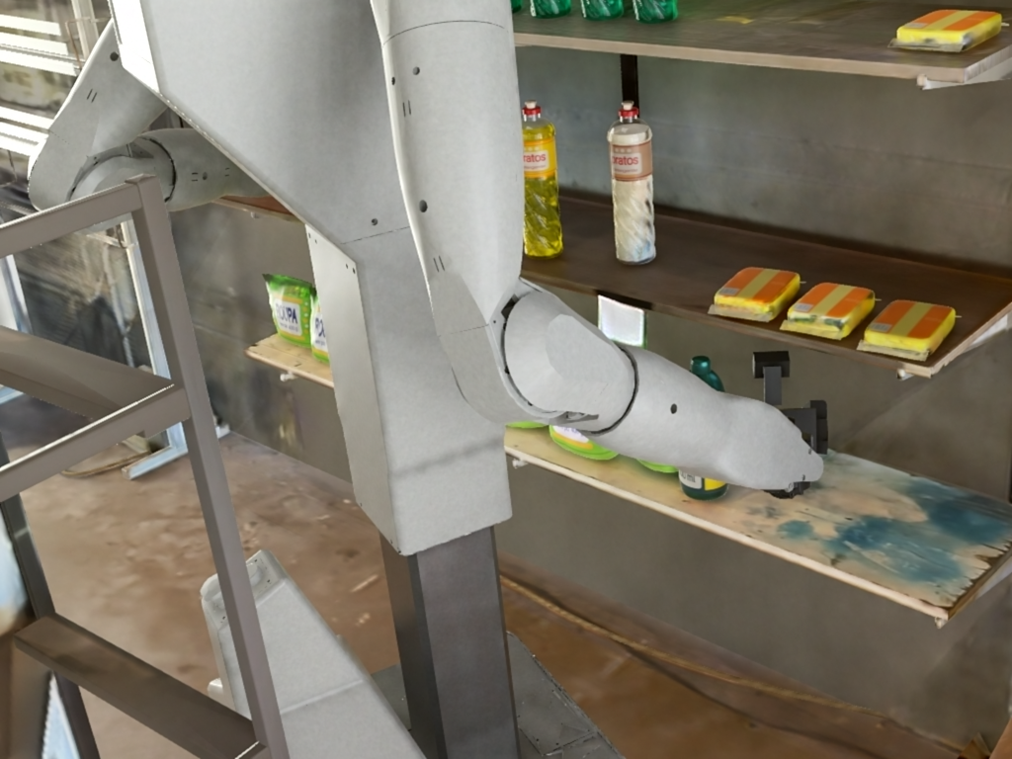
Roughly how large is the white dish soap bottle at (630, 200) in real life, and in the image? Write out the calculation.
Real size ≈ 21.9 cm
Edge pixels: (628, 116), (633, 264)
Apparent size = √((633 - 628)² + (264 - 116)²) = 148 px
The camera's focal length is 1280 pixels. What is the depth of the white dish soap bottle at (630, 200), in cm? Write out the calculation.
Depth = focal length × real size / apparent size = 1280 × 21.9 / 148 = 189.4 cm
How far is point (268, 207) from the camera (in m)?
2.345
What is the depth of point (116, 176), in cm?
148.9
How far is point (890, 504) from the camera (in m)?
1.869
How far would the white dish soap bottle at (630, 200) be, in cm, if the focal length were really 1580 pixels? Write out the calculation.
Depth = focal length × real size / apparent size = 1580 × 21.9 / 148 = 233.8 cm
